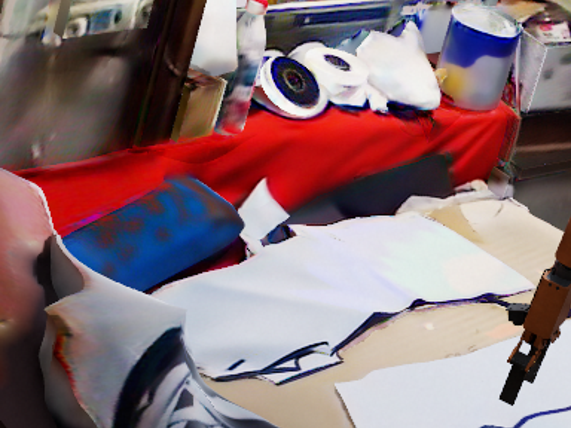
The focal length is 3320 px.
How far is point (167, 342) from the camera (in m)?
4.298
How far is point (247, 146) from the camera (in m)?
5.032
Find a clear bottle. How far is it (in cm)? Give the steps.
Position in the image: (247, 27)
Edges: (222, 134), (255, 14)
Size in pixels = √((255 − 222)² + (134 − 14)²) = 124 px
Actual size ≈ 19.4 cm
Depth = focal length × actual size / size in pixels = 3320 × 19.4 / 124 = 519.4 cm
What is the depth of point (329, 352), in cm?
474.3
